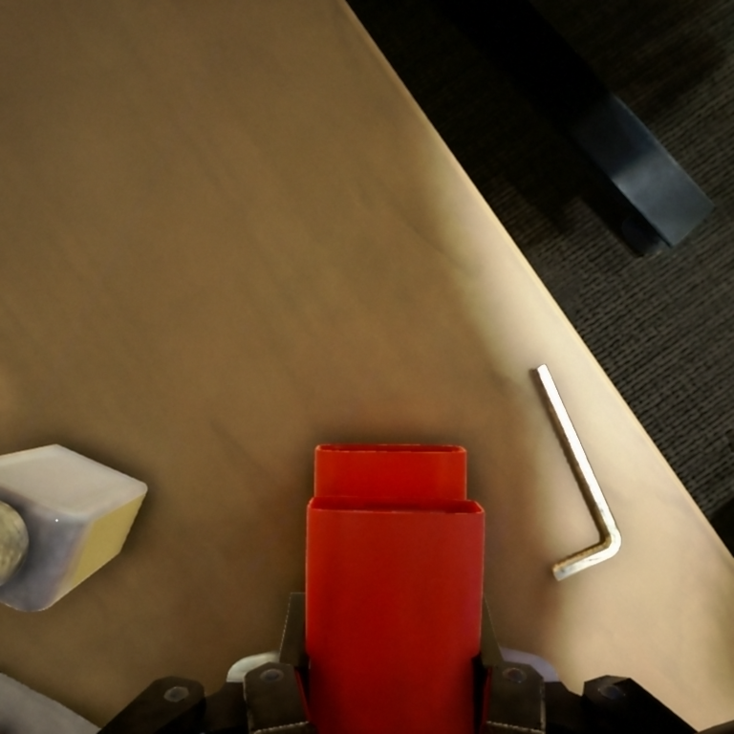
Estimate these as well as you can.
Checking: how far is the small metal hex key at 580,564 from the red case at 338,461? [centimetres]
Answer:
7.9 centimetres
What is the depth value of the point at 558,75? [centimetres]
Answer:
89.0 centimetres
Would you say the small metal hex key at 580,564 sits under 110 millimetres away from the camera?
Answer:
no
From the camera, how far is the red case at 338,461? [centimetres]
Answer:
18.2 centimetres
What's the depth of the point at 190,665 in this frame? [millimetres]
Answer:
206 millimetres
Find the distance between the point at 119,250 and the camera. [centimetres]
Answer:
20.7 centimetres
